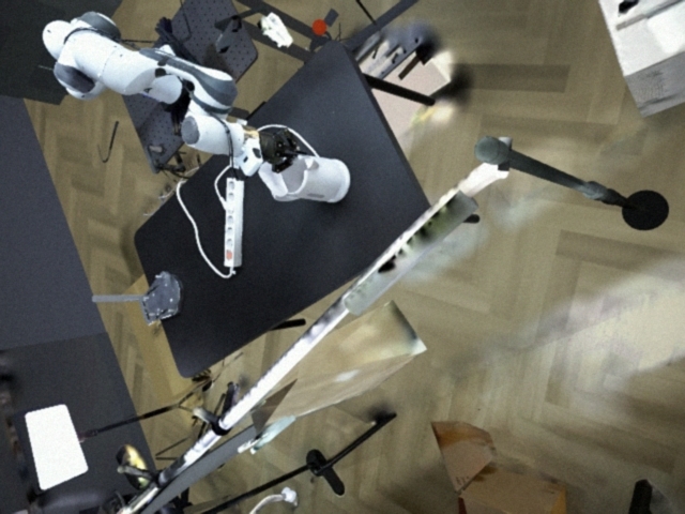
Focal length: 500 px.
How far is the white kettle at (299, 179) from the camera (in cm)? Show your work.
Actual size ≈ 12.5 cm
Endpoints: (299, 154), (299, 198)
Size in the image = 198 - 154 = 44 px
Distance = focal length × actual size / size in the image = 500 × 12.5 / 44 = 142.0 cm
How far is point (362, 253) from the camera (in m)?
1.551
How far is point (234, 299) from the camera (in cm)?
188.5
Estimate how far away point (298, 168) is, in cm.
155.2
